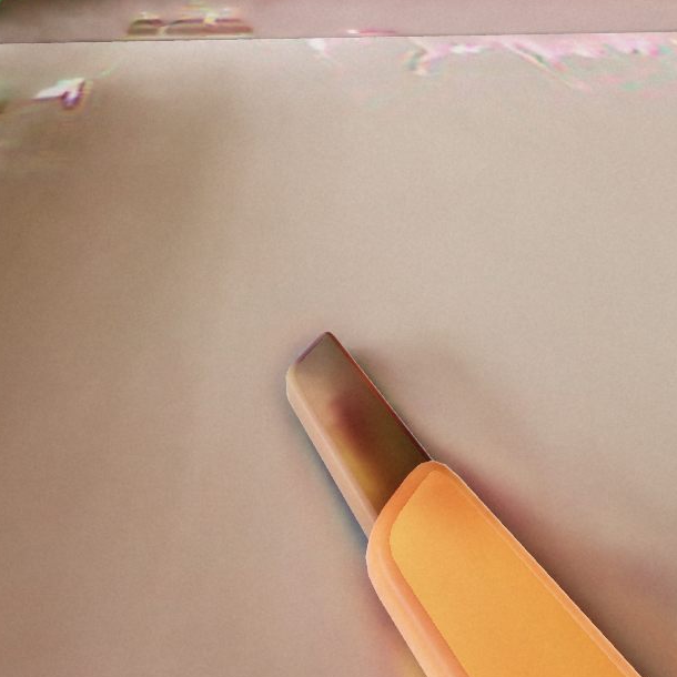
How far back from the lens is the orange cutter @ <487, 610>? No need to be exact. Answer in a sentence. It's about 0.08 m away.
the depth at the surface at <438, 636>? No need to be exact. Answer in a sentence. The depth is 0.08 m.
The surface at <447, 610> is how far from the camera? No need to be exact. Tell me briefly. Depth: 0.08 m.
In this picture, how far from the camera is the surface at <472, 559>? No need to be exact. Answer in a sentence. I'd estimate 0.09 m.
